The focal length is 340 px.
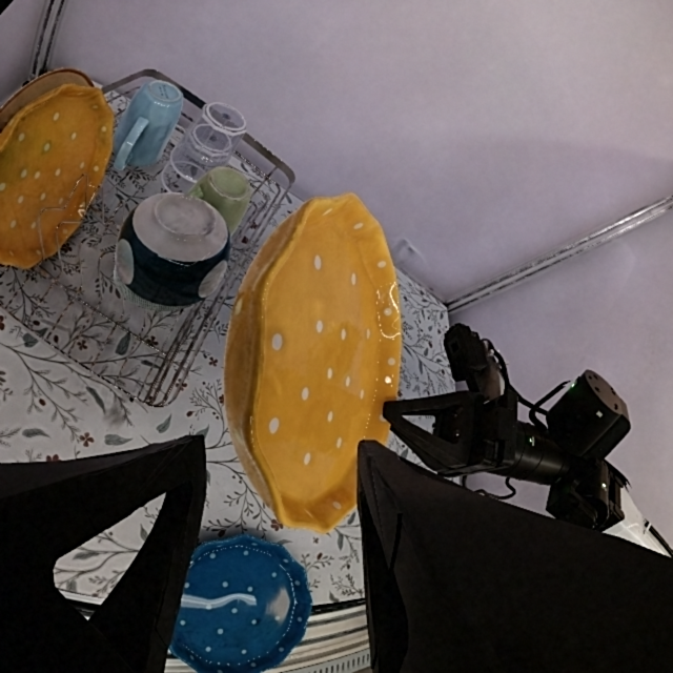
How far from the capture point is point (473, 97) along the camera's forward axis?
444 millimetres

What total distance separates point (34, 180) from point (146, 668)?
375mm

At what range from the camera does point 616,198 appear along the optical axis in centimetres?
55.4

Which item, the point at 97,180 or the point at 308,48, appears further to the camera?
the point at 308,48

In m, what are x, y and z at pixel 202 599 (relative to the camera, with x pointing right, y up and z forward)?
(-0.150, -0.294, 0.275)

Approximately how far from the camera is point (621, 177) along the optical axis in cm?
50.2

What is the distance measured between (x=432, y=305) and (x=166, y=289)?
29.03 inches

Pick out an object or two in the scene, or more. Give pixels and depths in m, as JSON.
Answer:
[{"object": "orange polka dot plate", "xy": [310, 423], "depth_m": 0.177}, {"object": "bowl", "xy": [174, 264], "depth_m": 0.247}, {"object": "blue mug", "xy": [144, 142], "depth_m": 0.345}, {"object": "silver wire dish rack", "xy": [272, 158], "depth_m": 0.458}]

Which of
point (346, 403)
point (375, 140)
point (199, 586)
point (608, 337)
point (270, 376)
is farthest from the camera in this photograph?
point (608, 337)

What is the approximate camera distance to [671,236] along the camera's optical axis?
499 mm

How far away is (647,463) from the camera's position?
43.8cm

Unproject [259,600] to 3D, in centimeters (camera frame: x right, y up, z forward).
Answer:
(-9.4, -32.2, 31.5)

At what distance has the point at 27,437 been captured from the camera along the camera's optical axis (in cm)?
22.8

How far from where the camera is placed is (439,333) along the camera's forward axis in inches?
33.32

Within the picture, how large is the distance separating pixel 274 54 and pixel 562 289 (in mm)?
822

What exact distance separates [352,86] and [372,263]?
0.419 m

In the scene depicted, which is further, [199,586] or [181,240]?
[199,586]

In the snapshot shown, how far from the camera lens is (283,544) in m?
0.381
